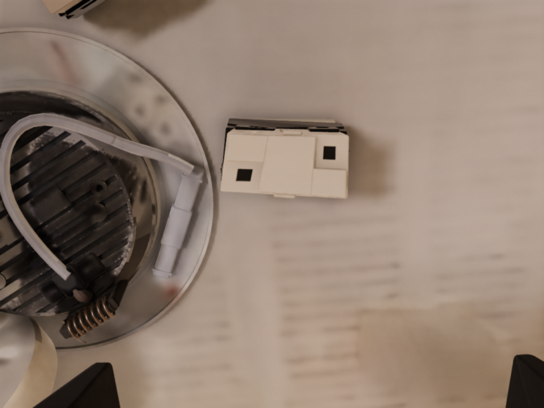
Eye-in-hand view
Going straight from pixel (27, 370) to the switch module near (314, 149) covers 11.1 cm.
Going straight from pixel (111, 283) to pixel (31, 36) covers 8.5 cm.
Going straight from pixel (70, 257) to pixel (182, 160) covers 4.9 cm.
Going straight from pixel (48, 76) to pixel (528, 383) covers 17.4 cm.
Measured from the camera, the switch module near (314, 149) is 18.9 cm away.
